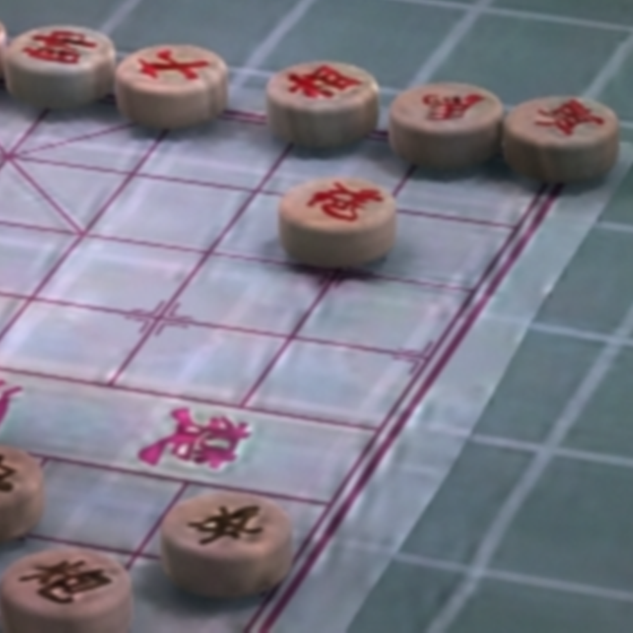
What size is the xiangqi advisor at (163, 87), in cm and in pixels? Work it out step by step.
True size: about 2.5 cm
Opposite edges: (115, 87), (227, 87)
Apparent size = 227 - 115 = 112 px
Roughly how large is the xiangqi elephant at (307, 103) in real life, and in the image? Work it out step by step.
True size: about 2.5 cm
Opposite edges: (264, 103), (379, 103)
Apparent size = 379 - 264 = 115 px
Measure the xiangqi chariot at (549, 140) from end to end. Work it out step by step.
True size: about 2.5 cm
Opposite edges: (504, 140), (619, 140)
Apparent size = 619 - 504 = 115 px
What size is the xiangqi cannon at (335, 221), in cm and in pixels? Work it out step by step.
True size: about 2.5 cm
Opposite edges: (278, 221), (397, 221)
Apparent size = 397 - 278 = 119 px
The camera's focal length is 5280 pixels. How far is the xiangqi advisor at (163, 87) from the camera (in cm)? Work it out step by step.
Distance = focal length * true size / apparent size = 5280 * 2.5 / 112 = 117.9 cm
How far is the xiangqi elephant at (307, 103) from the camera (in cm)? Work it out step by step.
Distance = focal length * true size / apparent size = 5280 * 2.5 / 115 = 114.8 cm
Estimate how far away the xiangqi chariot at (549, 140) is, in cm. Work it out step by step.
Distance = focal length * true size / apparent size = 5280 * 2.5 / 115 = 114.8 cm
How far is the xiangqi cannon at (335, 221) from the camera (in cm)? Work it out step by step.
Distance = focal length * true size / apparent size = 5280 * 2.5 / 119 = 110.9 cm
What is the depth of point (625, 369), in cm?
107.6
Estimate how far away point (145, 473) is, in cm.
104.6
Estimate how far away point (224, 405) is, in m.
1.069
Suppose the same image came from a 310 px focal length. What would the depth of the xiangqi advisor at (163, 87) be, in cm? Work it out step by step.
Distance = focal length * true size / apparent size = 310 * 2.5 / 112 = 6.9 cm
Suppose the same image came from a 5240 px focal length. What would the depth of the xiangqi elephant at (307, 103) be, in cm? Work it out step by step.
Distance = focal length * true size / apparent size = 5240 * 2.5 / 115 = 113.9 cm
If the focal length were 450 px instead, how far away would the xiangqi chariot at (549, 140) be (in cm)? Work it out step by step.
Distance = focal length * true size / apparent size = 450 * 2.5 / 115 = 9.8 cm
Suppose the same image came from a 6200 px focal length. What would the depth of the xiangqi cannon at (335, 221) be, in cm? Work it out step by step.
Distance = focal length * true size / apparent size = 6200 * 2.5 / 119 = 130.3 cm
